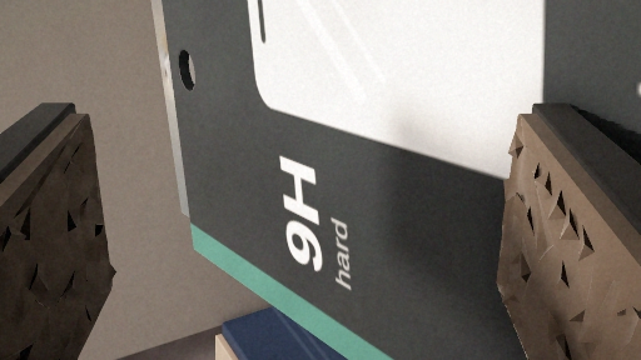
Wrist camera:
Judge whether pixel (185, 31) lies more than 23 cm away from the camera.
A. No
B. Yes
A. No
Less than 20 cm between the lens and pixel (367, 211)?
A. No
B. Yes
B. Yes
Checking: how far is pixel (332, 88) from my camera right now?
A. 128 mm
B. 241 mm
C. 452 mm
A. 128 mm
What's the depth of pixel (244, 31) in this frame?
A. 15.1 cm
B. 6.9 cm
A. 15.1 cm
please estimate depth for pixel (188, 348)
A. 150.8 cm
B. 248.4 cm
A. 150.8 cm
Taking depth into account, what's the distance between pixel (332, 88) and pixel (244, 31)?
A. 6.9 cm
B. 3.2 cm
B. 3.2 cm
